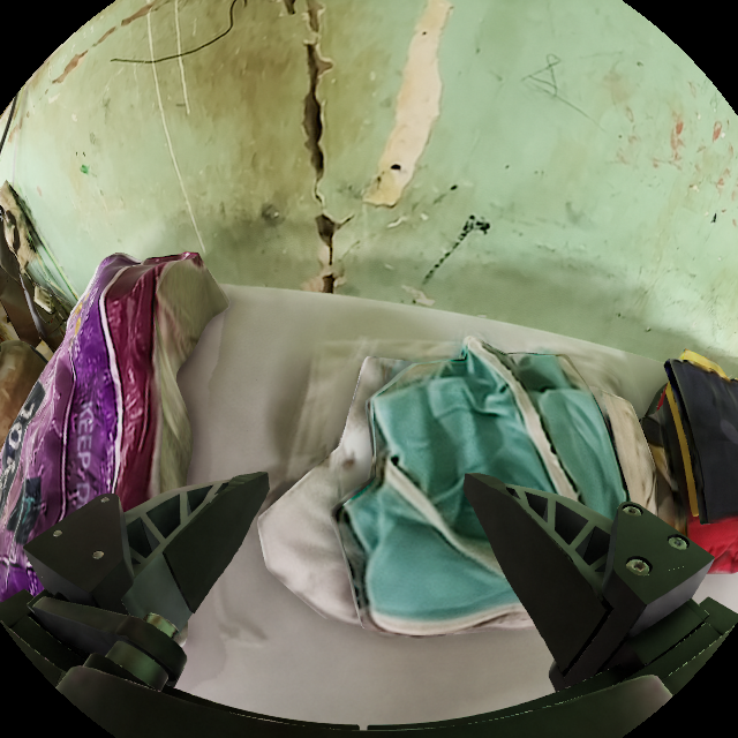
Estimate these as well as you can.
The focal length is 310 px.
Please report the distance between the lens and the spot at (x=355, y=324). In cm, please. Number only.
25
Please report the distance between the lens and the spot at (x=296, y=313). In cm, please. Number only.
26
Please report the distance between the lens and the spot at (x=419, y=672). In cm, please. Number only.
10
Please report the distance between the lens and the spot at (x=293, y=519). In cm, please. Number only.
14
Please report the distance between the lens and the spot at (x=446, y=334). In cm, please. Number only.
24
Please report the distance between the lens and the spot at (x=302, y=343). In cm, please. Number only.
24
